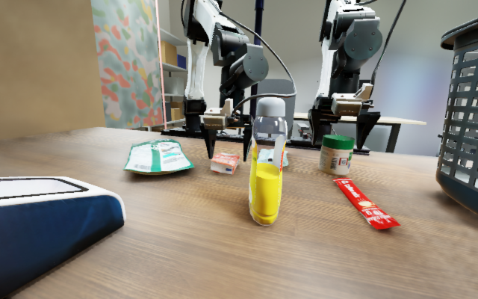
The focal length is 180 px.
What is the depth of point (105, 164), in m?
0.43
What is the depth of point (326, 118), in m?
0.59
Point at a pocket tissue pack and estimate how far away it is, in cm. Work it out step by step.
Position in the image: (219, 162)
Edge pixels: (210, 161), (237, 165)
Span in pixels = sqrt((237 - 210)^2 + (165 - 161)^2) = 27 px
Real span ≈ 6.1 cm
Distance from the camera = focal length * real span / span in pixels = 180 * 6.1 / 27 = 40.7 cm
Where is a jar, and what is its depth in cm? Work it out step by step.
Position in the image: (334, 158)
Edge pixels: (333, 175), (337, 148)
Span in pixels = sqrt((337 - 333)^2 + (175 - 148)^2) = 27 px
Real span ≈ 6.1 cm
Distance from the camera = focal length * real span / span in pixels = 180 * 6.1 / 27 = 40.7 cm
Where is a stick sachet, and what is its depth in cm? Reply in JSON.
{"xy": [361, 205], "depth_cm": 28.1}
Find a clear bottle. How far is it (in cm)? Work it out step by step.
Position in the image: (269, 149)
Edge pixels: (263, 225), (270, 117)
Span in pixels = sqrt((270 - 263)^2 + (225 - 117)^2) = 108 px
Real span ≈ 13.7 cm
Distance from the camera = focal length * real span / span in pixels = 180 * 13.7 / 108 = 22.8 cm
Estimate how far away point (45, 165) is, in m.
0.42
